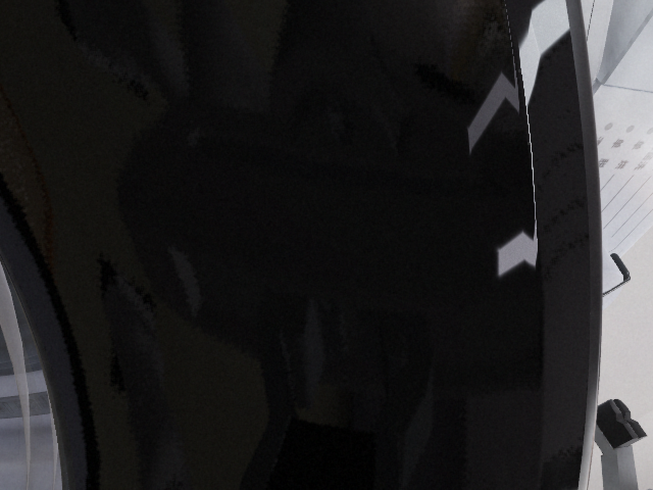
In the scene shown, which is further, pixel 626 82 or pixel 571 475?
pixel 626 82

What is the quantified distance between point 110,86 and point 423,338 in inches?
2.07

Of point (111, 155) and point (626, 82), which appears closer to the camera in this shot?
point (111, 155)

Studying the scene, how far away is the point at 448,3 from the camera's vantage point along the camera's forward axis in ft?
0.202

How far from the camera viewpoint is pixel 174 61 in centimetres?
6.4

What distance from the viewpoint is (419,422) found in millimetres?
77

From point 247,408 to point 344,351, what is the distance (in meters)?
0.018

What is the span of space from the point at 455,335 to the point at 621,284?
0.666 feet

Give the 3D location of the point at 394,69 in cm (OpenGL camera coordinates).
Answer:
(0.8, 2.1, -6.3)

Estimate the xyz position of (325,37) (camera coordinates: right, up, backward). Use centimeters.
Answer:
(0.0, 2.4, -6.2)

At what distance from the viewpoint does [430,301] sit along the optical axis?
72mm

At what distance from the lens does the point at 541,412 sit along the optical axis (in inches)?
3.09

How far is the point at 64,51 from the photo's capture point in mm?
65

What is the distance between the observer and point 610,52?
17.5 cm

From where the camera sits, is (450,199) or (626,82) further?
(626,82)

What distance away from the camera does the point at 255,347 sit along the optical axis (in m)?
0.076

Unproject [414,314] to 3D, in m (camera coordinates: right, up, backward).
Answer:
(0.012, -0.010, -0.073)

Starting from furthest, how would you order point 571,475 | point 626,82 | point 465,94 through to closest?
1. point 626,82
2. point 571,475
3. point 465,94

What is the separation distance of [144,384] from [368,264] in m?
0.041

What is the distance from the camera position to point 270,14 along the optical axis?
2.40 inches

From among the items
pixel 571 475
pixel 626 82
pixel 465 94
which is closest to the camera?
pixel 465 94

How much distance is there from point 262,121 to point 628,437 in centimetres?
22.7
